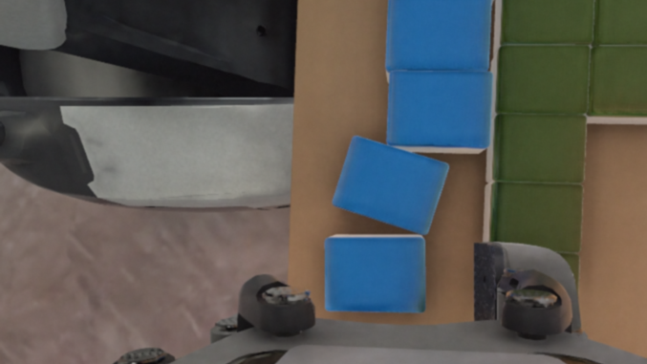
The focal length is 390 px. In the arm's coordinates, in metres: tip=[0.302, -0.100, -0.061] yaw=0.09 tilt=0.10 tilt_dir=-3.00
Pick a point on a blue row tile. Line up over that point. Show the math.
Blue row tile: at (376, 270)
Where the gripper would land: (387, 303)
Gap right in the picture ≈ -0.005 m
Gap up in the picture ≈ 0.013 m
Picture right, in the arm's axes = (cos(yaw), sin(yaw)) = (cos(0.09), sin(0.09)) = (0.996, 0.090)
Picture up, in the arm's axes = (-sin(yaw), cos(yaw)) = (-0.090, 0.996)
Move = gap right · picture right + gap up · picture up = -0.005 · (0.996, 0.090) + 0.013 · (-0.090, 0.996) = (-0.006, 0.012) m
Goal = tip + move = (0.302, -0.100) + (-0.006, 0.012) = (0.296, -0.088) m
Length of the move = √((-0.006)² + 0.012²) = 0.013 m
Lined up already (within 0.02 m)? 0.013 < 0.02, so yes
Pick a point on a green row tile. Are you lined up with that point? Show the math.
Green row tile: at (643, 93)
Where the gripper would land: (387, 303)
Gap right in the picture ≈ 0.102 m
Gap up in the picture ≈ 0.086 m
Picture right, in the arm's axes = (cos(yaw), sin(yaw)) = (cos(0.09), sin(0.09)) = (0.996, 0.090)
Picture up, in the arm's axes = (-sin(yaw), cos(yaw)) = (-0.090, 0.996)
Move = gap right · picture right + gap up · picture up = 0.102 · (0.996, 0.090) + 0.086 · (-0.090, 0.996) = (0.094, 0.095) m
Goal = tip + move = (0.302, -0.100) + (0.094, 0.095) = (0.396, -0.005) m
Length of the move = √(0.094² + 0.095²) = 0.134 m
Lined up (within 0.02 m)? 0.134 ≥ 0.02, so no
